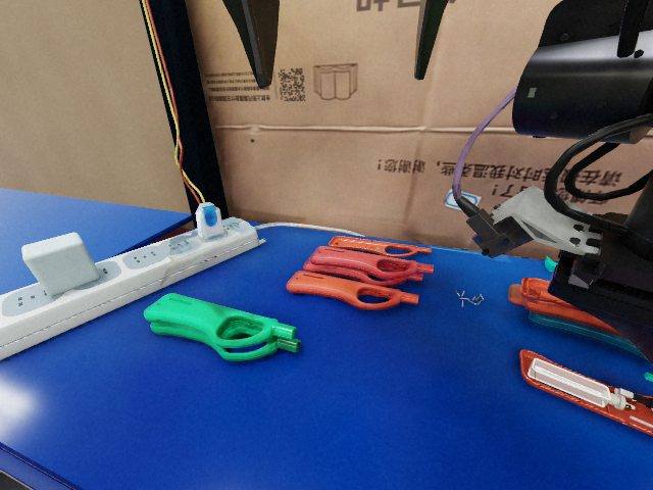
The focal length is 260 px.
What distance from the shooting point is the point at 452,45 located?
0.994 ft

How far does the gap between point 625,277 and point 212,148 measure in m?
0.502

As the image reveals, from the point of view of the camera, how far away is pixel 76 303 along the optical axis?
0.272 m

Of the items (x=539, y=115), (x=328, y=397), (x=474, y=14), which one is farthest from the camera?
(x=474, y=14)

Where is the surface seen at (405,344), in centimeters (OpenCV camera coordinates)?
(7.6, 9.6, 25.4)

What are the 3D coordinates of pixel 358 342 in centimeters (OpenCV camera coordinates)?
(3.1, 9.5, 25.7)

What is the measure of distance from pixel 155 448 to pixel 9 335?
0.634ft

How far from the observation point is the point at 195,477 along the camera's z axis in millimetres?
168

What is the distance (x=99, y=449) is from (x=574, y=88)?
371 millimetres

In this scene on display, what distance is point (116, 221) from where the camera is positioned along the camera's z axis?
0.518 meters

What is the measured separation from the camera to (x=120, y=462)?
175mm

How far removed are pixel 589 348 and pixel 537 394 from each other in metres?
0.089

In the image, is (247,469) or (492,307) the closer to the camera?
(247,469)

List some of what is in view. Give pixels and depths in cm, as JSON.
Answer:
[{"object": "red shell", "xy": [349, 255], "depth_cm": 34.0}, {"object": "orange shell", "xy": [305, 281], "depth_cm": 31.8}, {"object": "clear gas tank", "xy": [550, 378], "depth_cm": 21.0}, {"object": "white power strip", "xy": [63, 268], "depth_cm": 27.0}, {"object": "green shell", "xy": [208, 321], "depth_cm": 24.5}]

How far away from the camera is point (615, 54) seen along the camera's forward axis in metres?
0.130

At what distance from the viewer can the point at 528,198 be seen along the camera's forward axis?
19.5cm

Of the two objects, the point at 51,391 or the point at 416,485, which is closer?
the point at 416,485

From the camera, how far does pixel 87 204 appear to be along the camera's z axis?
1.971 ft
